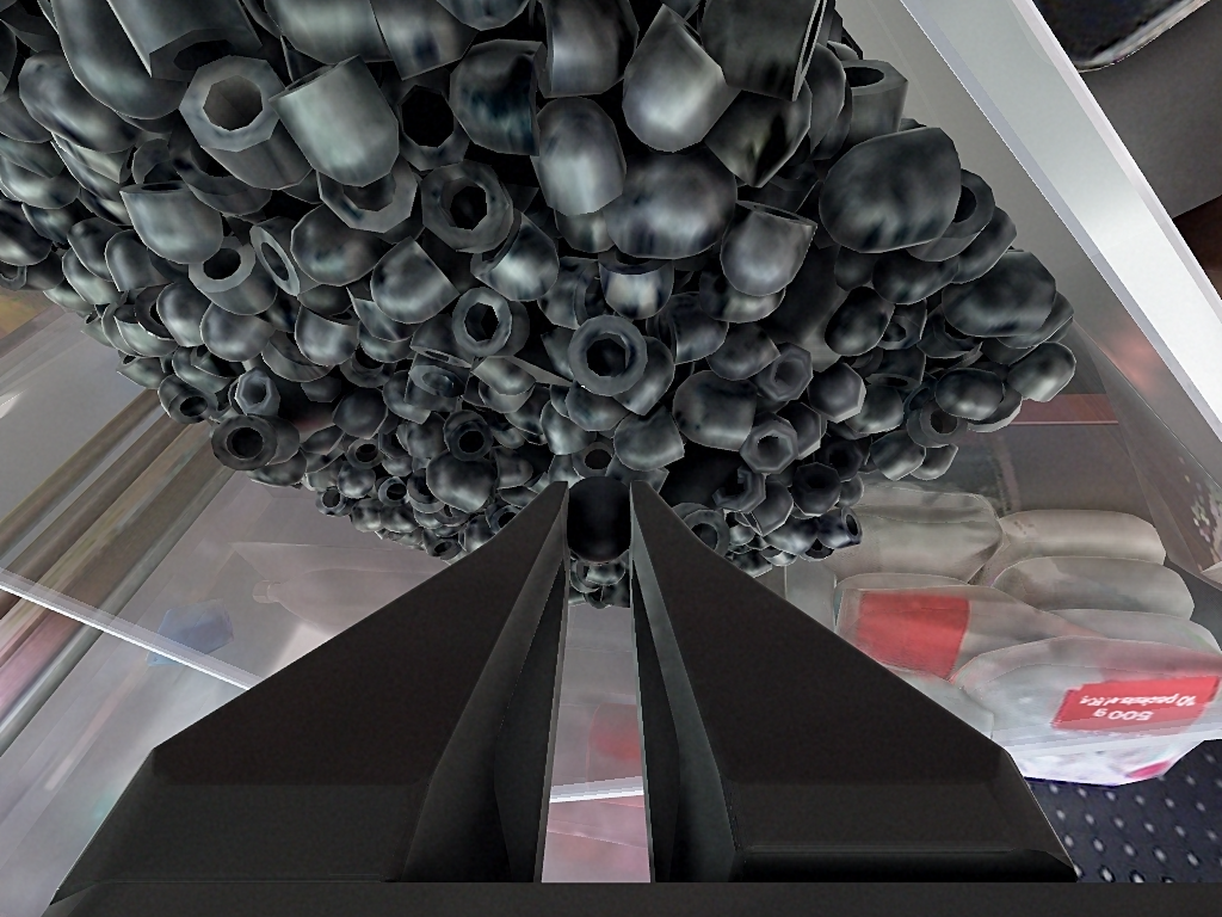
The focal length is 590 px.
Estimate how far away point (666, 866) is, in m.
0.076
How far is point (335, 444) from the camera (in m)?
0.179
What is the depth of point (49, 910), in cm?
3.2
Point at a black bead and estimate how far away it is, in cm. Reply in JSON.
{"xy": [591, 530], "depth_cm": 10.2}
